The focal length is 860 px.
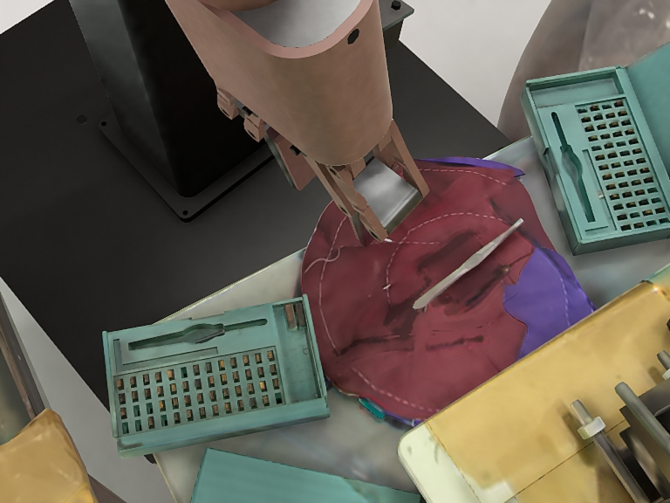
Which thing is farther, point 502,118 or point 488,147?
point 502,118

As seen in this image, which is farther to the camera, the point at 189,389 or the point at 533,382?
the point at 189,389

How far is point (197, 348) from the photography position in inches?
19.20

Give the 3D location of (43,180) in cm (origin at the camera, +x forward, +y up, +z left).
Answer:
(102.4, 8.5, 34.7)

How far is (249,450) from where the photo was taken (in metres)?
0.484

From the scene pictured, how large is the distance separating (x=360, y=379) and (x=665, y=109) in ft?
0.860

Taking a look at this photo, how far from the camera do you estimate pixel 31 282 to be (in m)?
0.973

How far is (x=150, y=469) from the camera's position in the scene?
1.216 metres

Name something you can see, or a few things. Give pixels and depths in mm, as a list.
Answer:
- tweezers (434, 291): 509 mm
- teal grid type tray (304, 394): 486 mm

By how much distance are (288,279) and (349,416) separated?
9.2 cm

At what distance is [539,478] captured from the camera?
0.422 metres

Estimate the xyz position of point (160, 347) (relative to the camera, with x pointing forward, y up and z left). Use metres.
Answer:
(0.488, -0.054, 0.099)

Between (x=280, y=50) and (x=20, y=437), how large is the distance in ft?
1.518

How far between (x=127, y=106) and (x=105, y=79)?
0.038 m

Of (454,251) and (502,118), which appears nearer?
(454,251)

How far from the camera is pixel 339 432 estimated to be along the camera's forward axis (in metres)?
0.489

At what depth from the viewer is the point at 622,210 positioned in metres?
0.530

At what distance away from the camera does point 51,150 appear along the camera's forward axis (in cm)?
104.0
